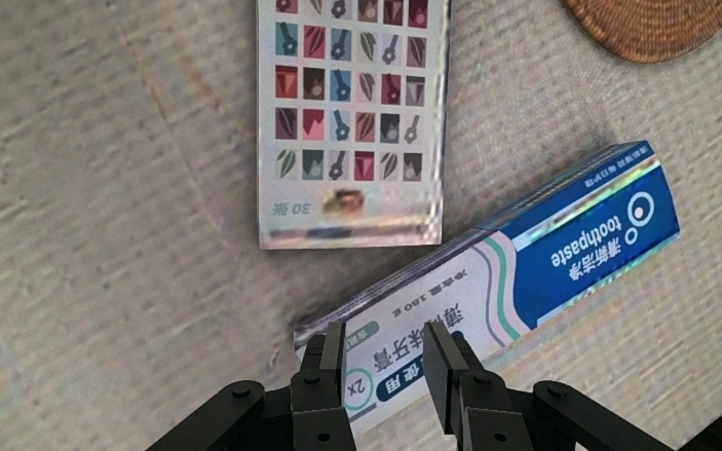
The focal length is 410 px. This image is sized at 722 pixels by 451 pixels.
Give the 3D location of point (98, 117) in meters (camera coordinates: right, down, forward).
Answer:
(-0.127, -0.052, 0.195)

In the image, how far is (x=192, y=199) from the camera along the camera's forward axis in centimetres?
21.0

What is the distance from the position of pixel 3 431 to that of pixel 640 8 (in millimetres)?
421

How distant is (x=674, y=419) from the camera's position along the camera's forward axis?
12.09 inches

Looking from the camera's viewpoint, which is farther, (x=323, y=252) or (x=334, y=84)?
(x=323, y=252)

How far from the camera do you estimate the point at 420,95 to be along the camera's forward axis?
0.700 ft

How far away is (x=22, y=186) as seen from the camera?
19.1 cm

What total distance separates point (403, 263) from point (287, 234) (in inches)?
2.90

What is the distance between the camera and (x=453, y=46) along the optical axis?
232 millimetres

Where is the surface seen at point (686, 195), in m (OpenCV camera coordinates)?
(0.223, -0.020, 0.284)

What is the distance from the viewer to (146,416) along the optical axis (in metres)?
0.218

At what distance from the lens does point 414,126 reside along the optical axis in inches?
8.45

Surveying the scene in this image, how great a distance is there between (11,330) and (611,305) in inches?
13.81

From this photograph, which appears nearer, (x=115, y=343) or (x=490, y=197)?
(x=115, y=343)

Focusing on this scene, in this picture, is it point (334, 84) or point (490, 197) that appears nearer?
point (334, 84)

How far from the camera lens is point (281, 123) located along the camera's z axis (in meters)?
0.199

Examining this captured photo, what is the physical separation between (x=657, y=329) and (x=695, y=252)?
0.198ft

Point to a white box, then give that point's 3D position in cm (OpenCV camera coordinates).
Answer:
[317, 123], at (-2.2, -5.1, 20.3)
